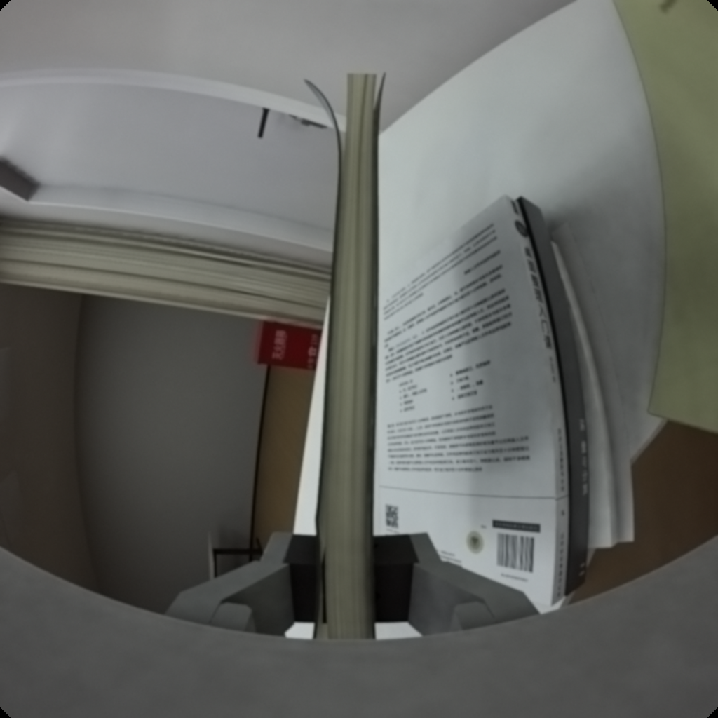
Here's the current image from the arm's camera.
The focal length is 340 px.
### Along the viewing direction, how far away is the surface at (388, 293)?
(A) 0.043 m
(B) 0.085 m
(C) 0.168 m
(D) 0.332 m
(D)

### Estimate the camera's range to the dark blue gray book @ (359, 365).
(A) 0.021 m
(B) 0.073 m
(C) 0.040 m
(B)

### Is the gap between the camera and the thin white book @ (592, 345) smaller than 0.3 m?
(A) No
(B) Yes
(B)

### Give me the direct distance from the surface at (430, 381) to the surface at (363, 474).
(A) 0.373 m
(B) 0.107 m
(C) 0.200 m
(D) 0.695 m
(C)

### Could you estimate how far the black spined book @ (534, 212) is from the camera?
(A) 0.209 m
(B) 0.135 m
(A)

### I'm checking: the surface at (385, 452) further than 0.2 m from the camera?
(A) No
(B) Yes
(B)

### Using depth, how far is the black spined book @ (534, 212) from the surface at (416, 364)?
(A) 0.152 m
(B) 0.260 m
(A)

